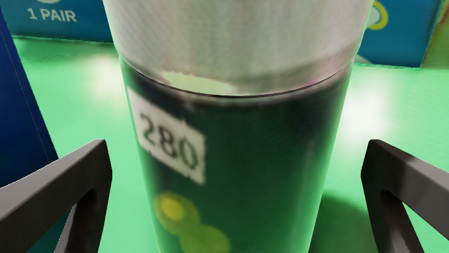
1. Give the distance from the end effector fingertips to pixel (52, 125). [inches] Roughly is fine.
6 in
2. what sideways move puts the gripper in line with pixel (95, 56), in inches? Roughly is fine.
4 in to the left
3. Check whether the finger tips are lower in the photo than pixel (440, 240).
no
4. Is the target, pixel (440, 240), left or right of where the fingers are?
right
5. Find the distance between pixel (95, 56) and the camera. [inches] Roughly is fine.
11 in
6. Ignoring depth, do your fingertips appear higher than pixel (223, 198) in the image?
yes
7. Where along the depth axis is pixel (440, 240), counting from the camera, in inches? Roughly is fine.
6 in
